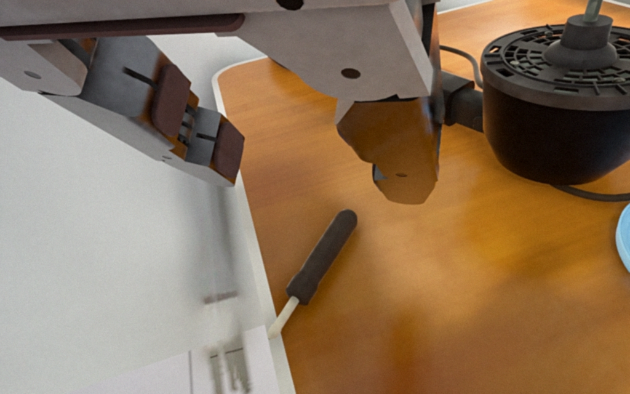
Operator: Calculate the distance from the black handled screwdriver @ x=307, y=274 to the black power cord @ x=608, y=196. Tell me briefly.
Robot: I'd say 22.1 cm.
Operator: What's the depth to the black handled screwdriver @ x=307, y=274? Tell me briefly.
Robot: I'd say 25.4 cm.
Operator: depth check: the spot at x=573, y=157 vs the spot at x=383, y=115, which is farther
Tell me briefly.
Robot: The spot at x=573, y=157 is the farther one.
Operator: Tell me how far into the scene the black fan motor assembly @ x=536, y=133 sits, measured from the camera. Tell me briefly.
Robot: 26.7 cm.
Operator: Give the depth of the black power cord @ x=608, y=196 relative to the camera. Tell me briefly.
Robot: The black power cord @ x=608, y=196 sits about 27.9 cm away.
Operator: Estimate how far from the lens the spot at x=461, y=54 is. Tell me briefly.
Robot: Maybe 43.2 cm.
Operator: what is distance of the spot at x=171, y=124 to the camera
Tell me briefly.
Robot: I'd estimate 17.7 cm.
Operator: Estimate depth: the spot at x=496, y=142. Tell me briefly.
Robot: Estimated at 30.4 cm.
